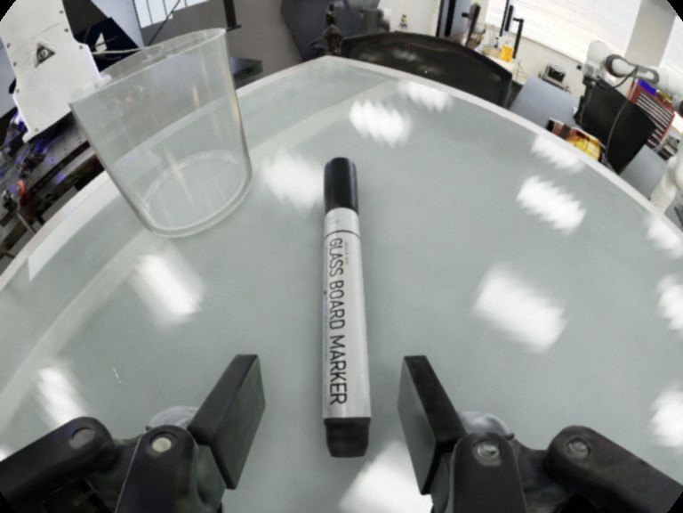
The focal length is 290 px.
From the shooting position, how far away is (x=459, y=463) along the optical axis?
36 millimetres

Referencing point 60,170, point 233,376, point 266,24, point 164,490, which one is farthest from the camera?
point 266,24

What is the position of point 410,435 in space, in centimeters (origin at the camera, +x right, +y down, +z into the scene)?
(1.9, 4.8, 6.5)

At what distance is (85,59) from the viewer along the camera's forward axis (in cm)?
23.5

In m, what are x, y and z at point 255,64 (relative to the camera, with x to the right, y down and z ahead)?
(-0.130, -0.290, 0.352)

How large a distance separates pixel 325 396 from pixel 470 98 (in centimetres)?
30.0

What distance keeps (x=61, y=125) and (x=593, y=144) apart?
1737 millimetres

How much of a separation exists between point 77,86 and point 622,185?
0.696m

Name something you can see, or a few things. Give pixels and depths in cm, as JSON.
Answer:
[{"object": "clear cup", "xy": [172, 178], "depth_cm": 10.5}, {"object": "marker", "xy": [348, 402], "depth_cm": 7.9}]

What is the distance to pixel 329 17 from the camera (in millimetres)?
903

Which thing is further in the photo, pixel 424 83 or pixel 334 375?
pixel 424 83

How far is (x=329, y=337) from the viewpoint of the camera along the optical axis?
94 millimetres

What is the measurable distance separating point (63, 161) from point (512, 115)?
1.747ft

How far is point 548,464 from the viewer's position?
0.033m

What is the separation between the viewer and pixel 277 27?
4.307 ft

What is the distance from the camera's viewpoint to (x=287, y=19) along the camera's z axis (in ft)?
4.219

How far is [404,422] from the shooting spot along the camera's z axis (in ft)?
0.239

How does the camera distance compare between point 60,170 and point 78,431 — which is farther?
point 60,170
